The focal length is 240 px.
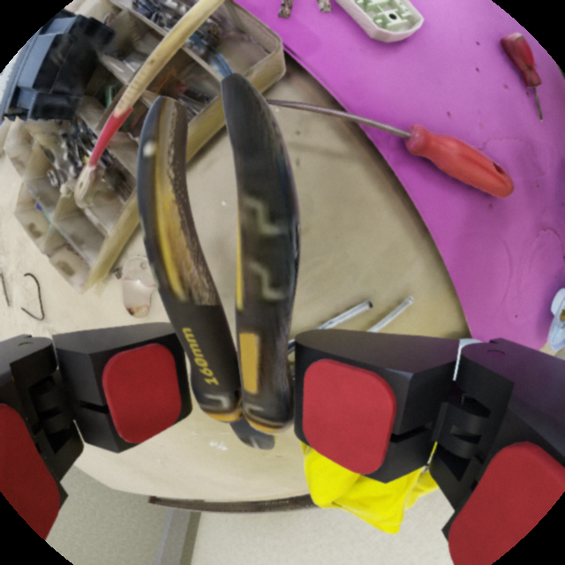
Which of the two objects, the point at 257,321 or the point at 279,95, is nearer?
the point at 257,321

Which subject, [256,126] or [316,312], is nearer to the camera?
[256,126]

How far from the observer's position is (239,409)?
0.294ft

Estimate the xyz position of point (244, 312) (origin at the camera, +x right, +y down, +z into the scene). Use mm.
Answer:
(-10, 8, 64)

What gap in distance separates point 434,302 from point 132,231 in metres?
0.290

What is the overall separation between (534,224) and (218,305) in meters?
0.284

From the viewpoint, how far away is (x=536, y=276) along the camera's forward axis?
0.163 m

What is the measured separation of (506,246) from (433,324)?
110mm

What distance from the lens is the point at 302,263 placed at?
7.58 inches

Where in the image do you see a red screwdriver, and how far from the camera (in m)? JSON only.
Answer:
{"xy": [433, 148], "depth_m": 0.111}

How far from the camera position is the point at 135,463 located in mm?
480

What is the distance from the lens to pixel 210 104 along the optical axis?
10.7cm

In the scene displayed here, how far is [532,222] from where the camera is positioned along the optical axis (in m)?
0.139

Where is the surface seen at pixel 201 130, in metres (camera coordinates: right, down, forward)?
(-0.052, -0.098, 0.128)

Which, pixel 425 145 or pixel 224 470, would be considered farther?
pixel 224 470

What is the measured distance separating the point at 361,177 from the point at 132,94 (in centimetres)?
16.5

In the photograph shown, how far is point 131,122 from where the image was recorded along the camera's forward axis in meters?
0.132

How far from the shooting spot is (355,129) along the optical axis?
145mm
